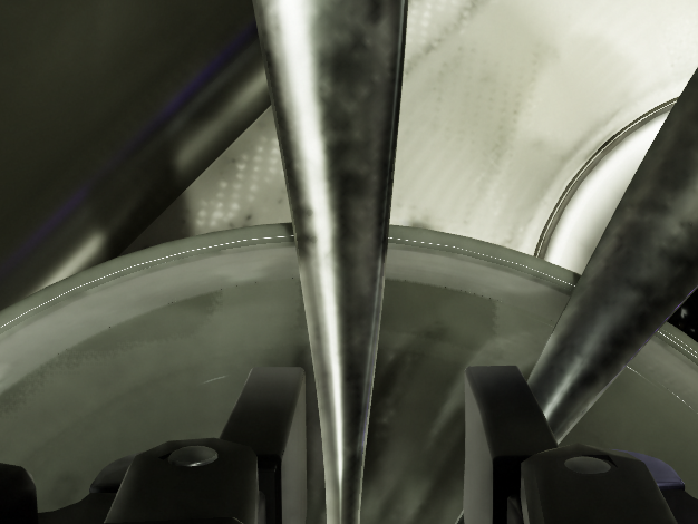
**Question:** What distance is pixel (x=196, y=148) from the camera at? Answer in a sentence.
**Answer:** The camera is 19.5 centimetres from pixel (x=196, y=148).

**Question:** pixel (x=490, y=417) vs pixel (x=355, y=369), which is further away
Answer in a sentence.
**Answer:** It would be pixel (x=355, y=369).

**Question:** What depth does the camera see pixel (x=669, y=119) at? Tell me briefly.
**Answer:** Estimated at 12.6 centimetres.

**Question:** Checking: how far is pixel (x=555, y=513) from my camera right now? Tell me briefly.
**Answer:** About 7.8 centimetres.

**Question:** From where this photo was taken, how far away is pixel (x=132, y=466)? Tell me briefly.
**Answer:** Looks like 8.8 centimetres.

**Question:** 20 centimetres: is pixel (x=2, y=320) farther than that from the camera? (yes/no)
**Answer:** no

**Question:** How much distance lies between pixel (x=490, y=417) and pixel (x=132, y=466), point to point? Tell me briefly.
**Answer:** Approximately 4.1 centimetres.

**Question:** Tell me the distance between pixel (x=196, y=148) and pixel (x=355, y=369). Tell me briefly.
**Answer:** Roughly 7.7 centimetres in a straight line.

